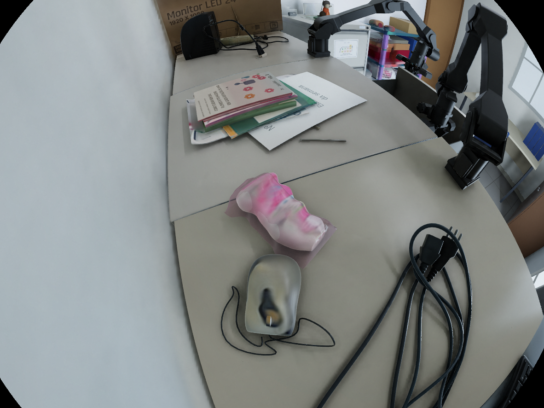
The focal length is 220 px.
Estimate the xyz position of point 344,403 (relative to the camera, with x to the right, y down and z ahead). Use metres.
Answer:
(0.088, 0.230, 0.163)

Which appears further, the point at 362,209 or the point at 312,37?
the point at 312,37

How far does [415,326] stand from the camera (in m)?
0.201

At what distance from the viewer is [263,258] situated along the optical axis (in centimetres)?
24.4

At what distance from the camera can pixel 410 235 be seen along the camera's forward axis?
26.9cm

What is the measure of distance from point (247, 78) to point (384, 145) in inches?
14.38

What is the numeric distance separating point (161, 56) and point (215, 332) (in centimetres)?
87.3

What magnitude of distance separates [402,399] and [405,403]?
0.016 meters

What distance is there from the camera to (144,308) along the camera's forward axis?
0.546ft

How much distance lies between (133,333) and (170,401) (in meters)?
0.077

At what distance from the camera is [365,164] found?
0.345 metres

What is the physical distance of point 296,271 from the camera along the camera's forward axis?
0.232m

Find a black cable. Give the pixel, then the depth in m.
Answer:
(446,253), 0.217 m

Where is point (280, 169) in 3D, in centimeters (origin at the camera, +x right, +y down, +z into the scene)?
(1.4, -5.7, 35.3)

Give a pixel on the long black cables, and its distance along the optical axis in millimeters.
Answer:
(388, 305), 218 millimeters

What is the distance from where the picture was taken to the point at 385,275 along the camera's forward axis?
245mm

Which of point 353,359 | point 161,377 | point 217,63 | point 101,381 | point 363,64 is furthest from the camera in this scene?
point 363,64

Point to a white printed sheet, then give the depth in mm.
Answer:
(326, 102), 446 mm

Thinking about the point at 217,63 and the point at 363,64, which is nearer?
the point at 217,63

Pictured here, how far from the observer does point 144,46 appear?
40.0 centimetres
